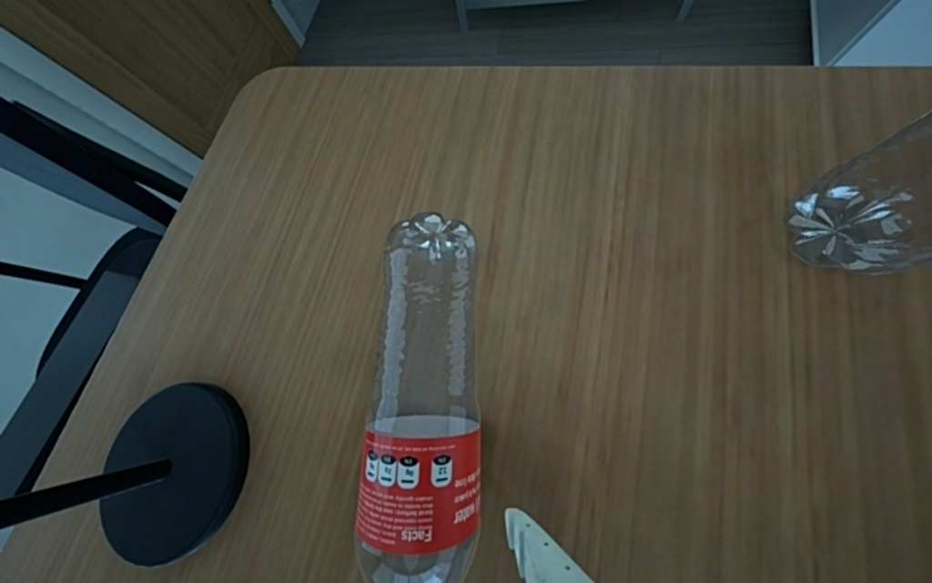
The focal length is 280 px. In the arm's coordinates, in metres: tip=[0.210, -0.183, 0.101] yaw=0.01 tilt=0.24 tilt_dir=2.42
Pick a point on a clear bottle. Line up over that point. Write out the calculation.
Clear bottle: pixel (438, 260)
Going straight down, the gripper lands at: (476, 483)
Error right in the picture ≈ -0.017 m
Error up in the picture ≈ 0.113 m
Picture right, in the arm's axes = (cos(yaw), sin(yaw)) = (cos(0.01), sin(0.01)) = (1.000, 0.010)
Picture up, in the arm's axes = (-sin(yaw), cos(yaw)) = (-0.010, 1.000)
Move = error right × picture right + error up × picture up = -0.017 × (1.000, 0.010) + 0.113 × (-0.010, 1.000) = (-0.018, 0.113) m
New position = tip + move = (0.210, -0.183) + (-0.018, 0.113) = (0.192, -0.070) m
Length of the move = √((-0.018)² + 0.113²) = 0.114 m
Lined up before moving (within 0.02 m)? 0.114 ≥ 0.02, so no
